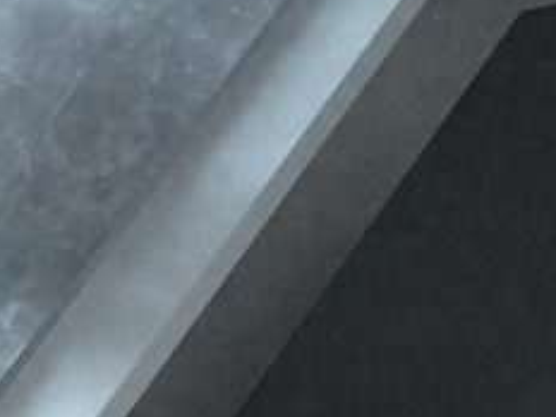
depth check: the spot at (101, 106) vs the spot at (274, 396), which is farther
the spot at (274, 396)
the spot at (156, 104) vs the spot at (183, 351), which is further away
the spot at (183, 351)
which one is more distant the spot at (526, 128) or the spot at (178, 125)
the spot at (526, 128)
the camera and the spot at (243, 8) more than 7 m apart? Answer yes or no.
no
